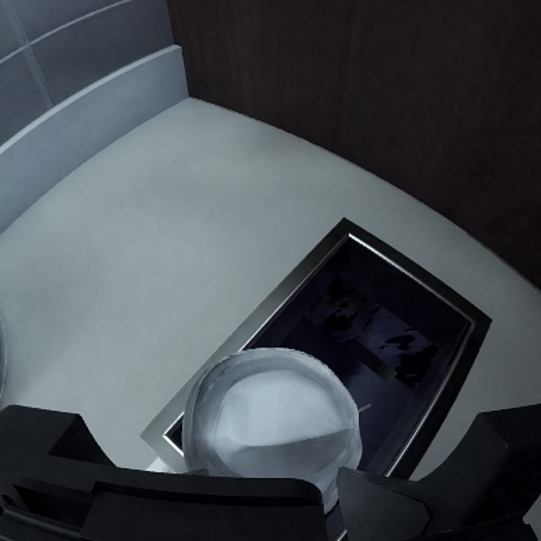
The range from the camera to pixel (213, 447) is 0.13 m.
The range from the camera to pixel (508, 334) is 0.27 m.
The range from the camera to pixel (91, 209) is 0.37 m.
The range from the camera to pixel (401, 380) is 0.59 m.
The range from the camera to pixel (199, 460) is 0.13 m.
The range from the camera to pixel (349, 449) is 0.13 m.
